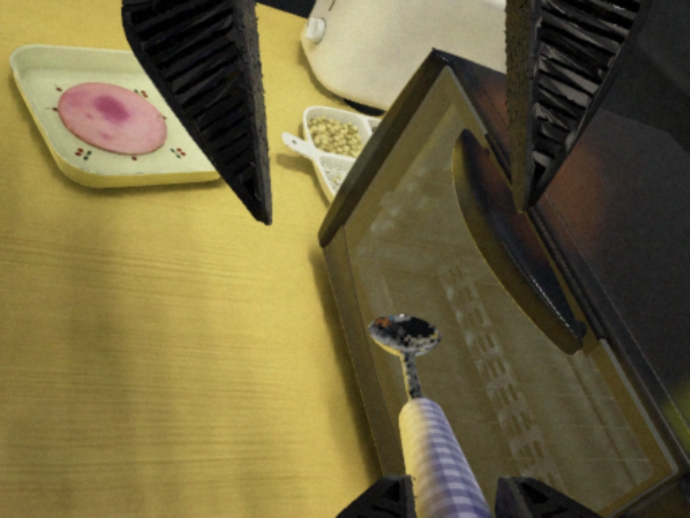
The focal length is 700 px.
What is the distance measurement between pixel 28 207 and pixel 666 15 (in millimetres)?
647

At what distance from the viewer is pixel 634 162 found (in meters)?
0.46

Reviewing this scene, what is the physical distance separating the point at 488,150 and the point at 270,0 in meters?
0.89

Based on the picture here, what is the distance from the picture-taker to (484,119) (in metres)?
0.40

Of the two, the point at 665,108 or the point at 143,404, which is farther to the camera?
the point at 665,108

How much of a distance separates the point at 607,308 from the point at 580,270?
0.02 meters

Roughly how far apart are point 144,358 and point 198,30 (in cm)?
31.1

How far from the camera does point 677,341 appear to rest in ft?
1.05

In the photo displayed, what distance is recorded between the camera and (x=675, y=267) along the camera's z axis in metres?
0.38

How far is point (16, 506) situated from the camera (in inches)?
13.46

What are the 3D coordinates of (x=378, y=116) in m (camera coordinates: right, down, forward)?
(0.037, -0.160, 0.791)

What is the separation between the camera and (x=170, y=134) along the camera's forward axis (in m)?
0.59

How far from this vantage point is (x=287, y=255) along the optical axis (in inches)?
22.01

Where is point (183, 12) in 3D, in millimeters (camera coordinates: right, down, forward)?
(-35, -54, 154)

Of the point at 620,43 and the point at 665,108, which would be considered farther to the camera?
the point at 665,108

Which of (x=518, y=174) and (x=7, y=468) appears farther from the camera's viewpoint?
(x=7, y=468)

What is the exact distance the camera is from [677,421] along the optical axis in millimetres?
279

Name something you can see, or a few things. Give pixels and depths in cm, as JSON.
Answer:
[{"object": "spoon", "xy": [442, 468], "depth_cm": 12.0}, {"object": "white square food dish", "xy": [66, 62], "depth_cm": 58.2}, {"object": "pink round ham slice", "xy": [121, 126], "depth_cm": 56.5}, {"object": "white divided tray", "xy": [294, 143], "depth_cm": 62.8}]
